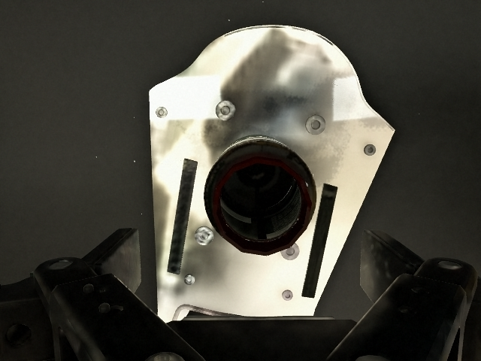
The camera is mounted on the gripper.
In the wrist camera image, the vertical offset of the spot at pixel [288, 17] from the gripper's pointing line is 0.130 m up.
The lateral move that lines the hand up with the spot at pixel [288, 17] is 0.035 m right.
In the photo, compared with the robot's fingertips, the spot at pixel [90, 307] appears lower.
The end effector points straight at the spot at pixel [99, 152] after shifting 0.122 m left and 0.024 m up.
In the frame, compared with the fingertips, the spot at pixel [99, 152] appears higher.
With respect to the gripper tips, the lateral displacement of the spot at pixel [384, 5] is 0.109 m right.
